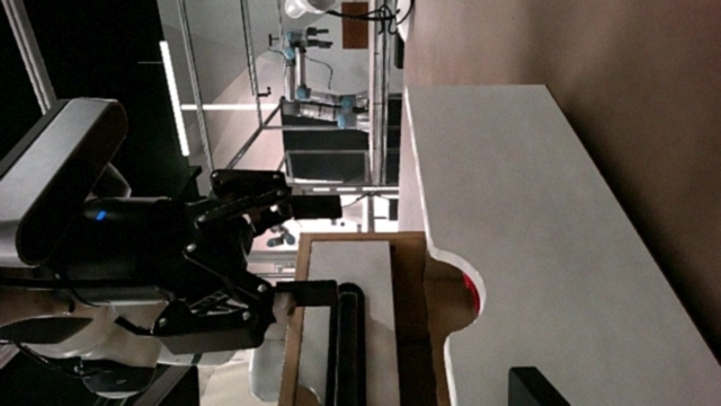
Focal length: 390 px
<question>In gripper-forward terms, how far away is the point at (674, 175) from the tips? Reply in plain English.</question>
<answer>Around 6.5 cm to go.</answer>
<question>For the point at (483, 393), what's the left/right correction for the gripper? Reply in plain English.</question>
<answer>From here, 4.4 cm to the right.</answer>
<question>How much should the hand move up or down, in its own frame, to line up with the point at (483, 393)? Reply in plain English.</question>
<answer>1.4 cm down relative to the gripper axis.</answer>
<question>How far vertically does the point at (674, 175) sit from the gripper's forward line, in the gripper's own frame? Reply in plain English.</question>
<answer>Move 6.0 cm up.</answer>
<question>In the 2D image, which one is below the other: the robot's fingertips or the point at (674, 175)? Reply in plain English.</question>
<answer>In the 2D image, the robot's fingertips are below the point at (674, 175).</answer>
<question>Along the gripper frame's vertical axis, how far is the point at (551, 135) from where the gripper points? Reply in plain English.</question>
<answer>Should be 8.2 cm up.</answer>
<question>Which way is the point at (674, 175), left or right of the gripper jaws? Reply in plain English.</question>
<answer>Confirmed: right.</answer>
